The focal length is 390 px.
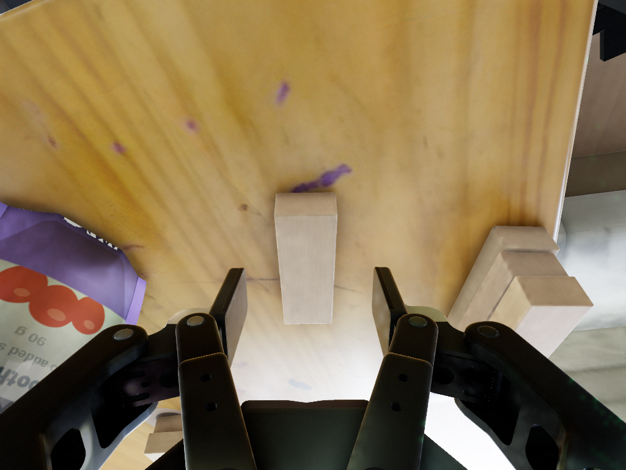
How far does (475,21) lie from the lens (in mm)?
119

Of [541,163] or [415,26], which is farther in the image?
[541,163]

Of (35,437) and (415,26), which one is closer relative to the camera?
(35,437)

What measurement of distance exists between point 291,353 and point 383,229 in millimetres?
118

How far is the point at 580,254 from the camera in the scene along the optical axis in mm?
1062

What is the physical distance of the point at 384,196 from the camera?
0.540ft

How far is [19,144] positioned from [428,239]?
6.81 inches

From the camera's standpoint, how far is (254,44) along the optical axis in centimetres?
12.2

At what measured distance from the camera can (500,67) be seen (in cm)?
12.9

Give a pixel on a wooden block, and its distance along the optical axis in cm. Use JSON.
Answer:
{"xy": [303, 213], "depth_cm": 15.2}

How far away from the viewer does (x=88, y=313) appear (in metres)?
0.16

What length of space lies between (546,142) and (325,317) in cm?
12.5

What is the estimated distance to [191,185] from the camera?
0.520ft

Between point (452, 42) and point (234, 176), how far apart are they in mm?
91

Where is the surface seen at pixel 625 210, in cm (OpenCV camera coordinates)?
(84.2, -6.7, 103.8)

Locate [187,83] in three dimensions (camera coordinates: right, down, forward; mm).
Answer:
(-42, -51, 130)

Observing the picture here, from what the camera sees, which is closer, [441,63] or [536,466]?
[536,466]

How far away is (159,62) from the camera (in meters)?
0.12
